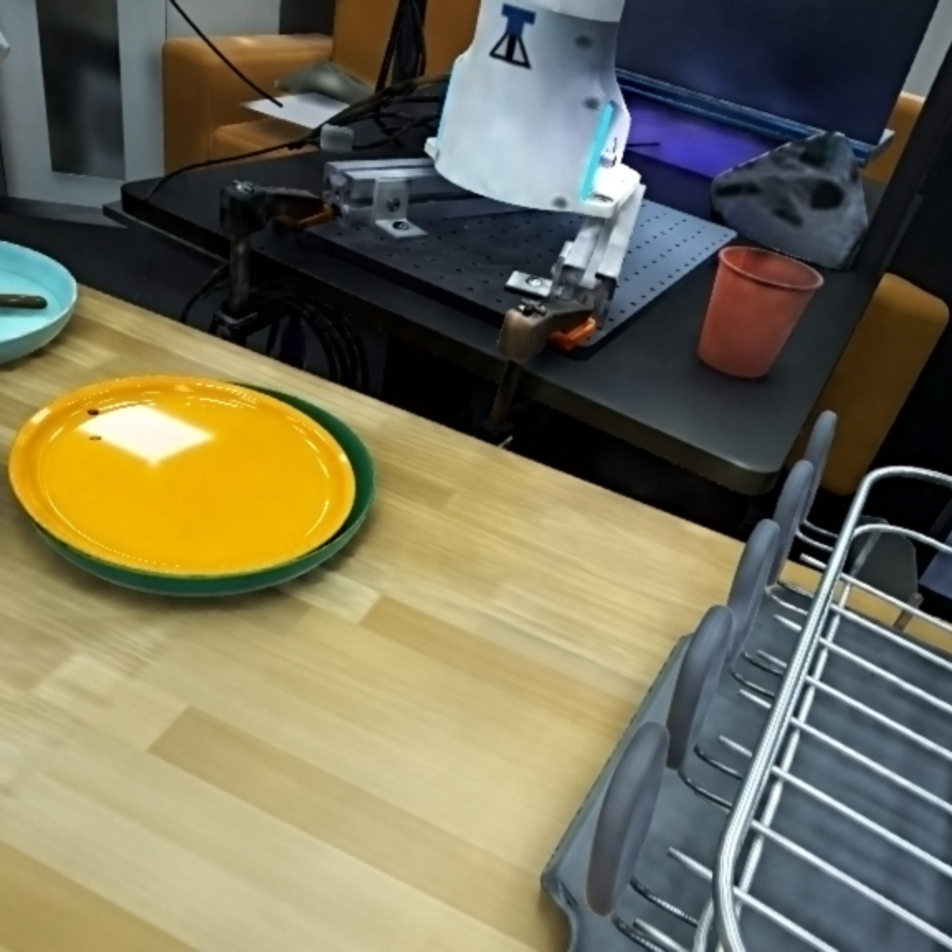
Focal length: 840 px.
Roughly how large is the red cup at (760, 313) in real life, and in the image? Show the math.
Actual size ~ 10.3 cm
Opposite edges: (747, 377), (773, 253)
Apparent size = sqrt((773 - 747)**2 + (377 - 253)**2) = 127 px
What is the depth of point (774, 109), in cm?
115.4
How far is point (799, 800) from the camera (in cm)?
35.8
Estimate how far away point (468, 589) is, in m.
0.459
